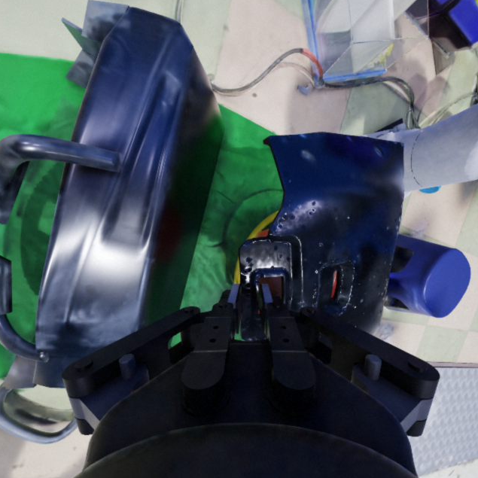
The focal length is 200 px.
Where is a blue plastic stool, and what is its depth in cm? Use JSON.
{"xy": [448, 277], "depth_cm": 48.3}
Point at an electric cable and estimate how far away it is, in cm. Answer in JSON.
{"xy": [314, 58], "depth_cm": 36.3}
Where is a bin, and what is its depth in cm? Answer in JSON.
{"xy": [449, 25], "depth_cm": 44.6}
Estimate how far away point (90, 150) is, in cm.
20.5
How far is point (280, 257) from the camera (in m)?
0.150
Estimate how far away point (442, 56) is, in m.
0.519
